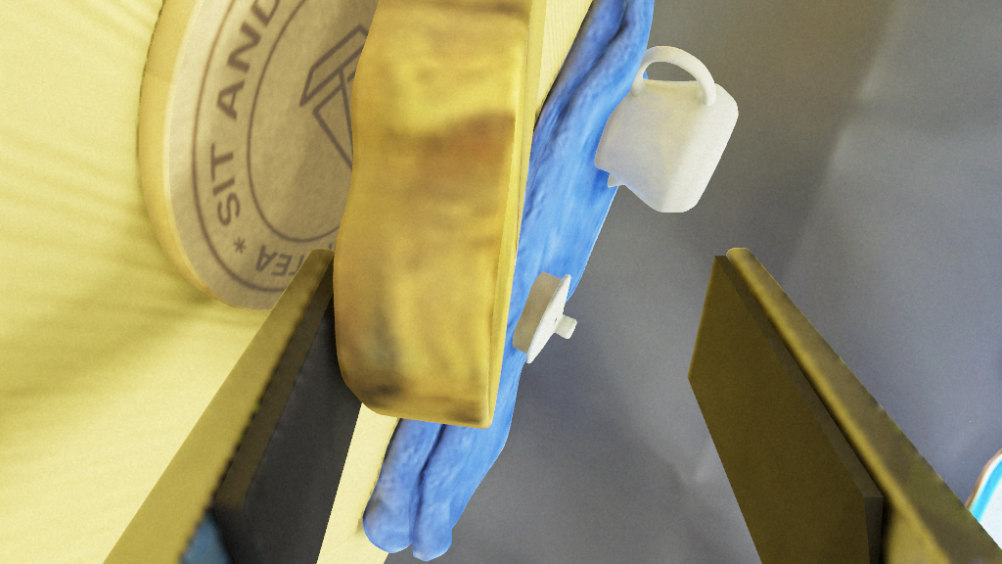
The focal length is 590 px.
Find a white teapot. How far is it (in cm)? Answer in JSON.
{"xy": [674, 155], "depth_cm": 34.3}
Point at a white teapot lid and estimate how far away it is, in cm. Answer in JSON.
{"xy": [546, 316], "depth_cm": 34.5}
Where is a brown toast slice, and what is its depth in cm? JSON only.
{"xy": [442, 352], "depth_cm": 8.8}
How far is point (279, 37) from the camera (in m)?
0.10
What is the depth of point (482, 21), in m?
0.09
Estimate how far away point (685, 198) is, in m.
0.36
